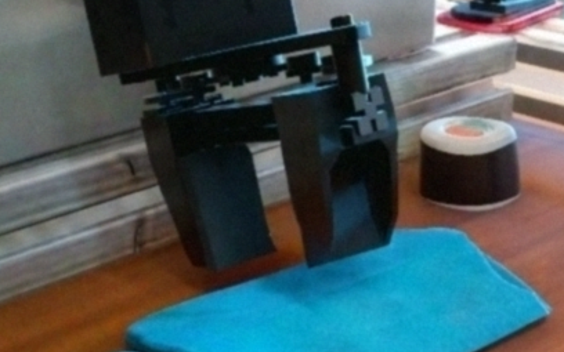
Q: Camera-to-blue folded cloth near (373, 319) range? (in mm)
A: 323 mm
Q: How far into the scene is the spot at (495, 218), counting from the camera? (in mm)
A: 414 mm
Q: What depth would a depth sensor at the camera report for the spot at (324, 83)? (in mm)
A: 301 mm
